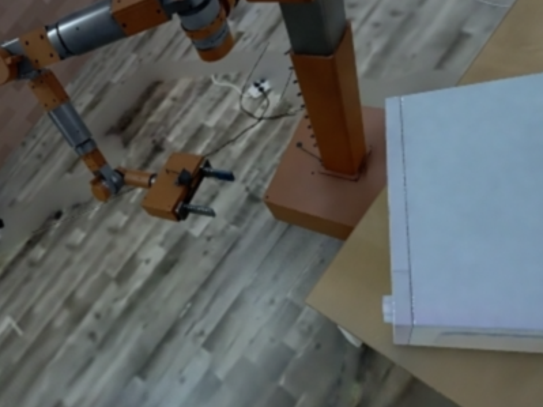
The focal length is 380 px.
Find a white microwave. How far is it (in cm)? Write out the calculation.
Location: (467, 248)
Endpoints: (479, 83), (523, 351)
Span in the image = sqrt((523 - 479)^2 + (351 - 83)^2) = 272 px
Real span: about 48.8 cm
Depth = focal length * real span / span in the image = 380 * 48.8 / 272 = 68.2 cm
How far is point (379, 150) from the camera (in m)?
1.593
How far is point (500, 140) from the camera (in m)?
0.668
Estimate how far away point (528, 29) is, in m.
1.001
